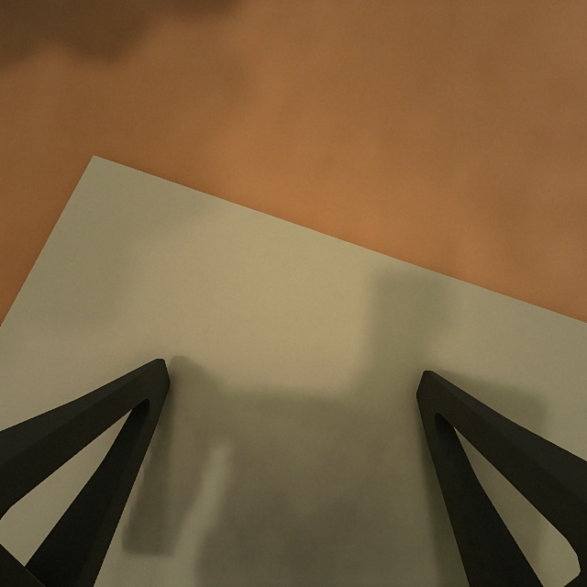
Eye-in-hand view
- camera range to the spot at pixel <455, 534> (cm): 8.3
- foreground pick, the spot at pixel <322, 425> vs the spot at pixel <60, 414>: spot at pixel <60, 414>
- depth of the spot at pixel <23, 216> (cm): 12.9
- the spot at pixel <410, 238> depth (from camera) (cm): 12.7
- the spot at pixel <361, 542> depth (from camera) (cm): 10.3
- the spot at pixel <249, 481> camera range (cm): 10.7
